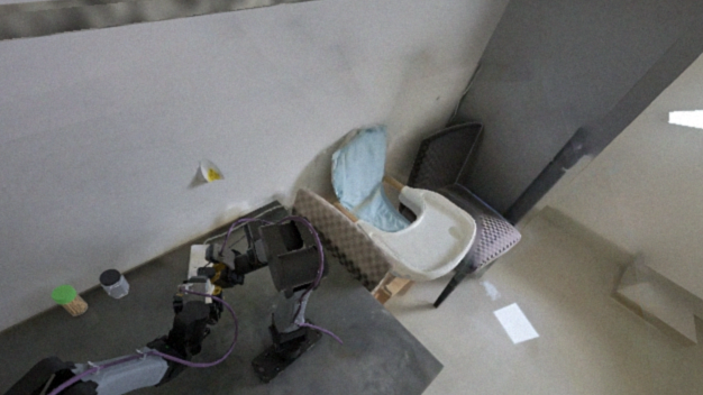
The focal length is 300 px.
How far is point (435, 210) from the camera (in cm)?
134.7
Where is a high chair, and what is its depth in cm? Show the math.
Position in the image: (421, 248)
Opposite edges: (359, 127), (434, 279)
Span in the image = sqrt((434 - 359)**2 + (279 - 127)**2) = 169 px
Real span ~ 67.0 cm
Distance from the camera = focal length * real span / span in the image = 300 * 67.0 / 169 = 118.9 cm
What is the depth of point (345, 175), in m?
1.289
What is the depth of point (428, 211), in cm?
133.7
